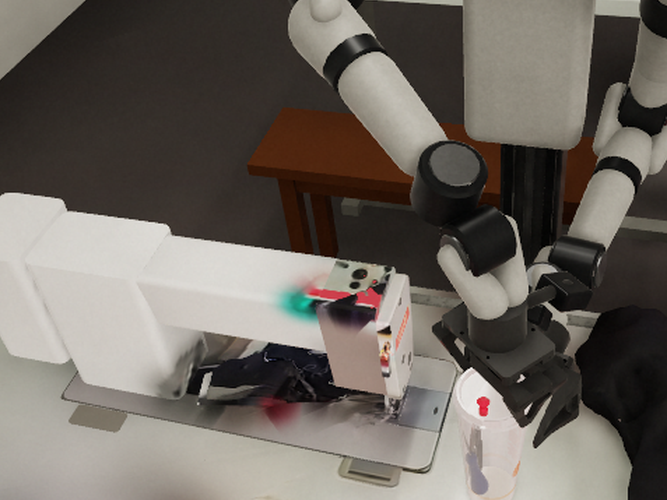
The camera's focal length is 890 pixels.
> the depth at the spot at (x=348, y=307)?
0.983 metres
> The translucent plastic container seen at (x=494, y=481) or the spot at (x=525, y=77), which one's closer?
The translucent plastic container seen at (x=494, y=481)
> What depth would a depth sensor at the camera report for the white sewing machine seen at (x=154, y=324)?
1.115 metres
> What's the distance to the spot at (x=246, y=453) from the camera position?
1.132 metres
